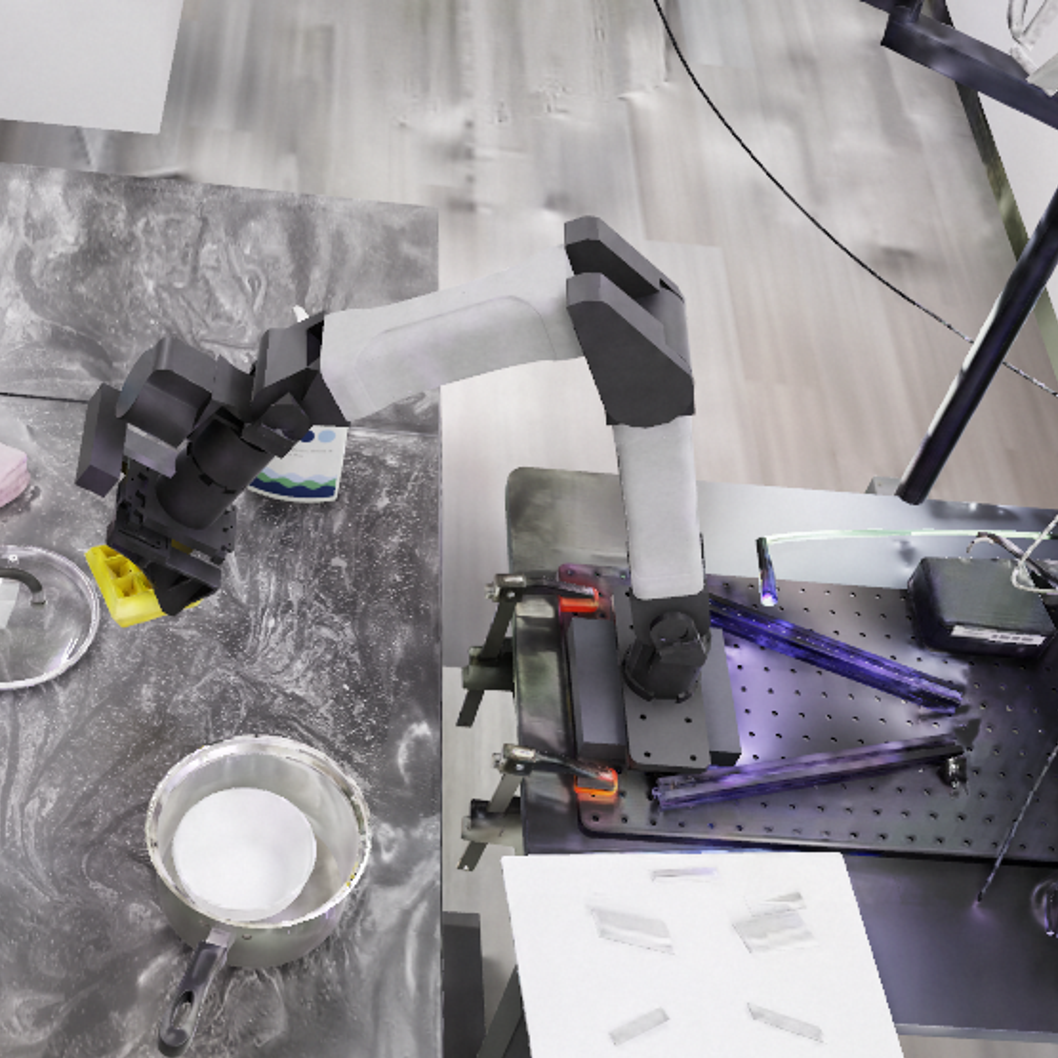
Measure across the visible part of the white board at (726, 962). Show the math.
Physical span ≈ 29.7 cm
Edges: (518, 968), (872, 958)
Span in pixels = √((872 - 518)² + (968 - 958)²) = 354 px
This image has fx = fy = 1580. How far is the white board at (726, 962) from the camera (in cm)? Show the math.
Depth = focal length · physical span / span in pixels = 1580 · 29.7 / 354 = 132.6 cm
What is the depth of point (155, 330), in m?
1.714
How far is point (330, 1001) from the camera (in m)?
1.268
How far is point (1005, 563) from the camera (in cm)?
152.9
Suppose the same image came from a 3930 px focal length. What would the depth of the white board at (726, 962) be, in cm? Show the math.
Depth = focal length · physical span / span in pixels = 3930 · 29.7 / 354 = 329.7 cm
